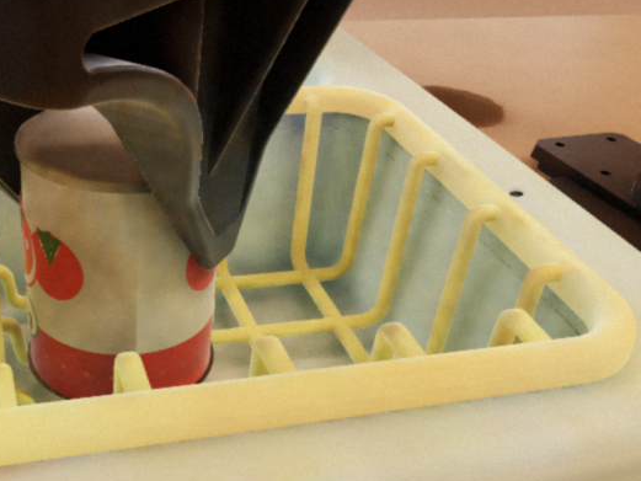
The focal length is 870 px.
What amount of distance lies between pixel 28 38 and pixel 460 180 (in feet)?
0.531

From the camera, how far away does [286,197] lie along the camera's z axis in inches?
10.81

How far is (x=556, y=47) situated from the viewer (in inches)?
31.74

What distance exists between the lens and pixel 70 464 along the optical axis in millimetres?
128

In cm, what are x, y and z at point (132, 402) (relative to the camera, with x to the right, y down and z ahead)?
(-3.0, 2.6, 13.3)

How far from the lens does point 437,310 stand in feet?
0.771

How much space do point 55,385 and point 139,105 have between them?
109mm

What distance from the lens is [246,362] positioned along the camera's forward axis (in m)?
0.242

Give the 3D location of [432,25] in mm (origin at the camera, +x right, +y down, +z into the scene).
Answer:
(98, -194, 824)

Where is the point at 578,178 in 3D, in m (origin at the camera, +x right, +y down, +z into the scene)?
(0.147, -0.035, 0.538)

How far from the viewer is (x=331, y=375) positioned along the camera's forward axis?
14.7 cm

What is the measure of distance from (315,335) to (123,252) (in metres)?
0.096

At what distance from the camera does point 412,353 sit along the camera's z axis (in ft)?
0.514

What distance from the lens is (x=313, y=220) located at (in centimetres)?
28.2

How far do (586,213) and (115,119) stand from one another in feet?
0.468

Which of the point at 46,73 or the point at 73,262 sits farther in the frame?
the point at 73,262

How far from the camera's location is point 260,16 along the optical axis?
5.74 inches

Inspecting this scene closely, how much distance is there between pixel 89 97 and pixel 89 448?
7.0 centimetres

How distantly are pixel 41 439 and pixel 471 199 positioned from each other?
0.420 ft
